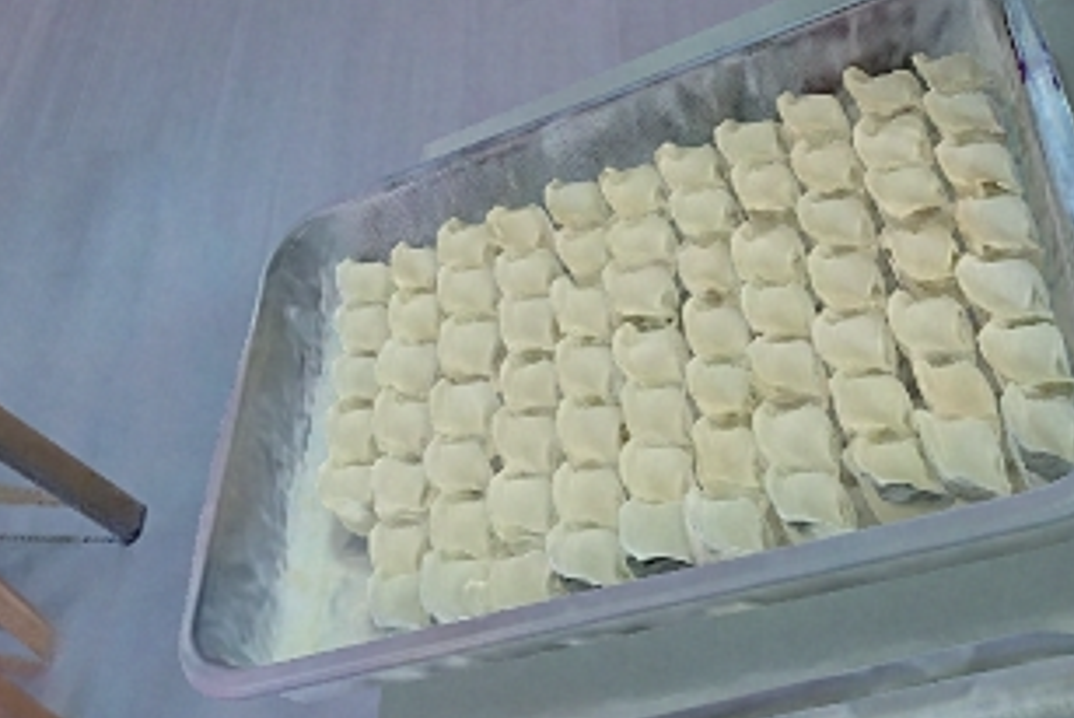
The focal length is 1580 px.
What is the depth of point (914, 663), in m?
0.48
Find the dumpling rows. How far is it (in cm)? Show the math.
Location: (505, 334)
Endpoints: (440, 359), (1049, 310)
Size in pixels = √((1049 - 440)² + (359 - 310)²) = 611 px
Actual size ≈ 25.9 cm
Distance from the camera = focal length × actual size / size in pixels = 1580 × 25.9 / 611 = 67.0 cm
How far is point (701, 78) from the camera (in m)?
0.73
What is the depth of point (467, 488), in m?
0.66
